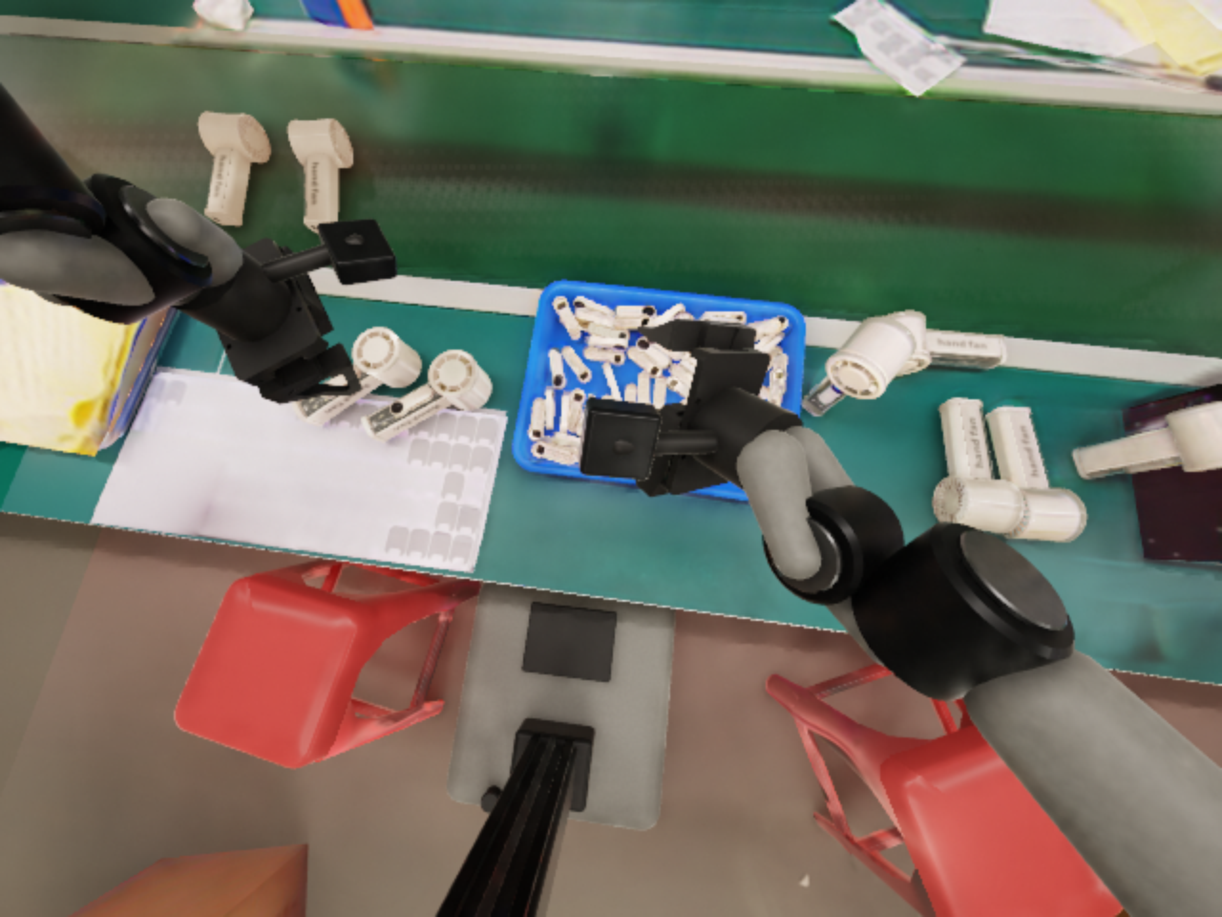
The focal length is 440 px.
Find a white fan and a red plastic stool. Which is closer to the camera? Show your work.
White fan: pixel (888, 346), depth: about 41.3 cm
Red plastic stool: pixel (256, 642), depth: about 77.1 cm
Depths: 41.3 < 77.1
Closer to the camera: white fan
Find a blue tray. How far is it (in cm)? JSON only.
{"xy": [550, 323], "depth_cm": 58.0}
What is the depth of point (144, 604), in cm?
125.5
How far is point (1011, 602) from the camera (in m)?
0.172
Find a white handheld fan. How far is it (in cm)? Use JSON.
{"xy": [373, 363], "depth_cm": 53.4}
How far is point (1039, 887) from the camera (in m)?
0.658
